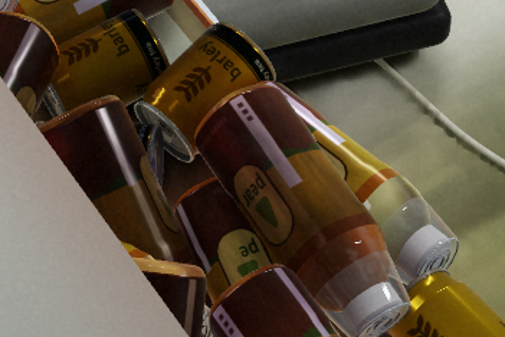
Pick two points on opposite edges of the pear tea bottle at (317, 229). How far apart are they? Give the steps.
Physical span ~ 19.1 cm
Edge pixels: (222, 99), (389, 329)
Span in the image = sqrt((389 - 222)**2 + (329 - 99)**2) = 284 px
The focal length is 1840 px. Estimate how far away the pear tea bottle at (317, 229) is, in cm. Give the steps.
Depth = focal length * physical span / span in the image = 1840 * 19.1 / 284 = 123.7 cm
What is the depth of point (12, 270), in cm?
99.4
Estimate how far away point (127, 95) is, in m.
1.41
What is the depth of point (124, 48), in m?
1.40
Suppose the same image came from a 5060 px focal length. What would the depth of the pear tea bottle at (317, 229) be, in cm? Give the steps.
Depth = focal length * physical span / span in the image = 5060 * 19.1 / 284 = 340.3 cm
